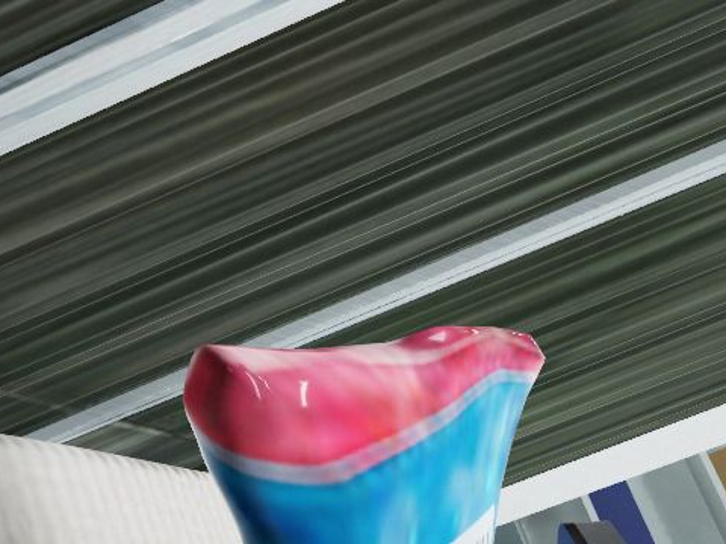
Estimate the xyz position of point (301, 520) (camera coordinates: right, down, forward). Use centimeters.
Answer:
(-0.9, 3.6, 14.9)

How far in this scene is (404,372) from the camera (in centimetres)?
18.2

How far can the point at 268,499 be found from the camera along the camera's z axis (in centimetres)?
14.6

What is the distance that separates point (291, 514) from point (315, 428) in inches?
0.51

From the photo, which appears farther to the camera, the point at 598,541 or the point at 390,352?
the point at 390,352

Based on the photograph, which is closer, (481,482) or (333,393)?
(333,393)

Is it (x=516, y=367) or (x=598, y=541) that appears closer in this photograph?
(x=598, y=541)

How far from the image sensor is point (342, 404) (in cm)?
16.0

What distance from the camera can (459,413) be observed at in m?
0.202

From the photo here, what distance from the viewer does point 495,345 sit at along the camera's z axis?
22.3cm

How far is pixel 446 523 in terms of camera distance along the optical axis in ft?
0.657

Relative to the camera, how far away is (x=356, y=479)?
158 mm

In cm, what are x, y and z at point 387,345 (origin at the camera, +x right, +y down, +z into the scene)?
(0.5, 1.3, 18.5)

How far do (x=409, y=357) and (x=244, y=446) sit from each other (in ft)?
0.171

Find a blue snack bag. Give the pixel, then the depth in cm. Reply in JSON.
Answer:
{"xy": [372, 438], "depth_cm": 16.5}

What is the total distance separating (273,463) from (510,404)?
0.108m

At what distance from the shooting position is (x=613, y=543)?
13.7 cm

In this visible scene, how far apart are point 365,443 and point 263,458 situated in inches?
0.95
